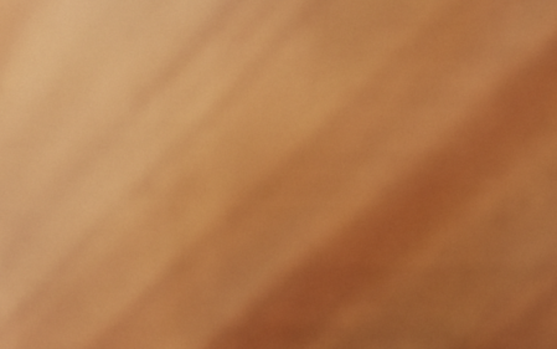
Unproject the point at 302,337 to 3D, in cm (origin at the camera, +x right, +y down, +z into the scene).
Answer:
(0.3, 2.0, 8.6)

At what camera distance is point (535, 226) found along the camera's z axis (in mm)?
77

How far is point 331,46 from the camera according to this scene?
0.07m

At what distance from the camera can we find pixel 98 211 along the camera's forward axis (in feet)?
0.26

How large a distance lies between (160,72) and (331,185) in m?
0.02

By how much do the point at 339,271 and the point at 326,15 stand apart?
0.03 metres

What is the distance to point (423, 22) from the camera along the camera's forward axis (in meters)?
0.07

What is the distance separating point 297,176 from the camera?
0.246 feet

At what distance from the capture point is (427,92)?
7.0 cm

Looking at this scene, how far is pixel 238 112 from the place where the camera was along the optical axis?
71mm

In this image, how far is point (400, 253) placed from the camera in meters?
0.08

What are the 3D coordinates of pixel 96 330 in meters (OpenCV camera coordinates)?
(-0.023, 0.020, 0.087)

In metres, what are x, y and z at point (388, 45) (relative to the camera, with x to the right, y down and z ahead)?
(0.011, -0.013, 0.067)

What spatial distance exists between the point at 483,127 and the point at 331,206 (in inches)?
0.73

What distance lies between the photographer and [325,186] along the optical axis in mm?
76
